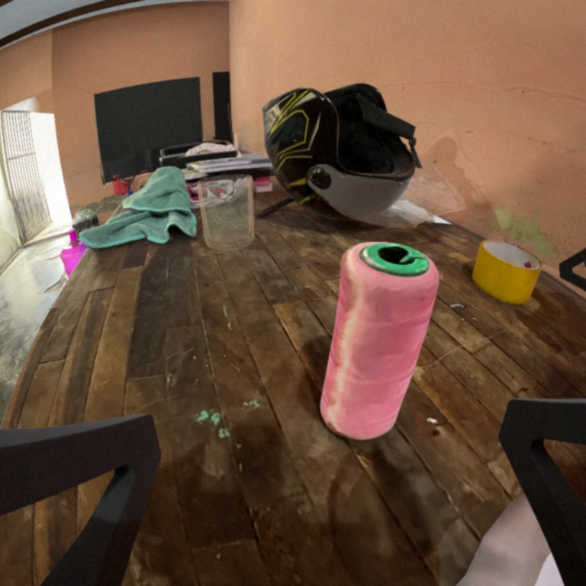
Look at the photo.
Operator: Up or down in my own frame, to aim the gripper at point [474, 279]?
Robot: up
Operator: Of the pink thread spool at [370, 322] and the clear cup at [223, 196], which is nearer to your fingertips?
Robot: pink thread spool
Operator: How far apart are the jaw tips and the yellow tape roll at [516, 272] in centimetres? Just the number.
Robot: 32.3
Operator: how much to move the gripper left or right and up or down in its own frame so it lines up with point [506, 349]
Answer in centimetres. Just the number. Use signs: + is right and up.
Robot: +19.1, -3.6
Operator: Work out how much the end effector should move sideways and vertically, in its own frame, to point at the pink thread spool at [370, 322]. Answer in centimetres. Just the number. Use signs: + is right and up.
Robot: +1.9, +1.9
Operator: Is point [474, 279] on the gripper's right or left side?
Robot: right
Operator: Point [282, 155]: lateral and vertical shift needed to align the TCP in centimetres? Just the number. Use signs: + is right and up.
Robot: -2.6, +19.0
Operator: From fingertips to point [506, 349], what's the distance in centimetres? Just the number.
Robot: 24.7
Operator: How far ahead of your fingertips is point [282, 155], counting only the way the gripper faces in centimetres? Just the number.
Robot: 34.7
